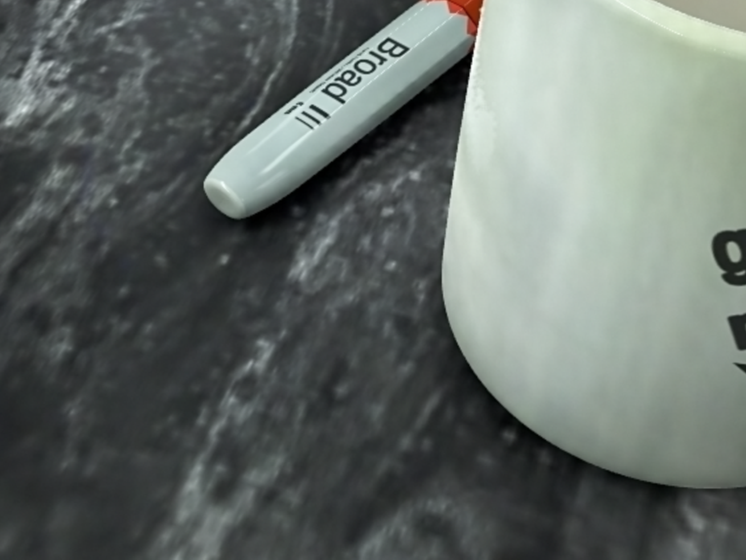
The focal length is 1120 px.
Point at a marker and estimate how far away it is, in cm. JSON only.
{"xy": [326, 127], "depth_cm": 27.3}
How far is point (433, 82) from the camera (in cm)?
30.5
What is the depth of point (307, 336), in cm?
24.7
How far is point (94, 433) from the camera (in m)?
0.231
